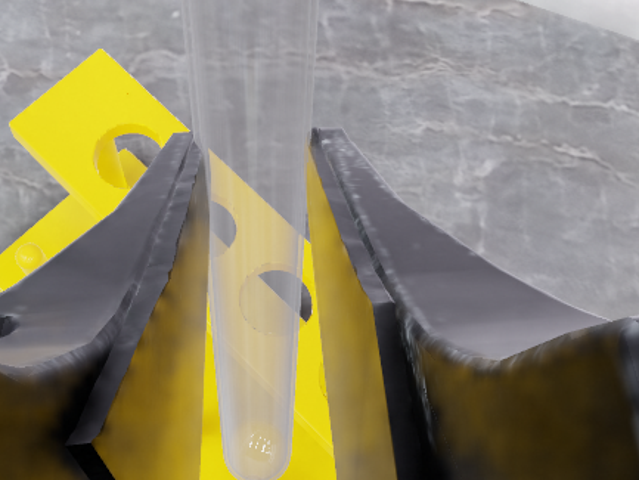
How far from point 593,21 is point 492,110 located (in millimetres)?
69

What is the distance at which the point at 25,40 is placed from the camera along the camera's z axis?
38.7cm

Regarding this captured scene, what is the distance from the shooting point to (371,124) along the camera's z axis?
0.388 meters

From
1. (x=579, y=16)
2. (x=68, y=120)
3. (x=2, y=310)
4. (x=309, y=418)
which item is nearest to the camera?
(x=2, y=310)

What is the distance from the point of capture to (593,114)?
39.8 centimetres

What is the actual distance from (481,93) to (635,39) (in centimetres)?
7.6

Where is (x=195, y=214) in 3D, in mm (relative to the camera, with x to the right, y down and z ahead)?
(-16, -3, 119)

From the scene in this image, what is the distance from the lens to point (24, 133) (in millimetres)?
275

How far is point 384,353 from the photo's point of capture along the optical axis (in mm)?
79

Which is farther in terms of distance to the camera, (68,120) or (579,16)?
(579,16)

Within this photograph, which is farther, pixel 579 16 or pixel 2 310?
pixel 579 16

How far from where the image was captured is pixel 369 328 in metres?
0.084

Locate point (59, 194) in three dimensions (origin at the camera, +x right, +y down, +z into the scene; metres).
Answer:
(-0.106, -0.019, 0.366)

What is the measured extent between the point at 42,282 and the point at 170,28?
32.6cm

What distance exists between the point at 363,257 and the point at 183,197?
0.029 meters

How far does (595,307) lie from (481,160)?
0.075m

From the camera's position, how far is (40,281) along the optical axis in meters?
0.086

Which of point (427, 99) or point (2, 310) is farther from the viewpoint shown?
point (427, 99)

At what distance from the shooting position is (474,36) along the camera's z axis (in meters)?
0.406

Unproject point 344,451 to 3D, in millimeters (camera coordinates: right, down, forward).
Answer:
(3, 26, 115)

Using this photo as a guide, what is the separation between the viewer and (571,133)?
1.293 ft

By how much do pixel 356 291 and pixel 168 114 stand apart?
0.202 meters

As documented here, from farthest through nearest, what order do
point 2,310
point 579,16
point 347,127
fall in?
point 579,16 > point 347,127 > point 2,310
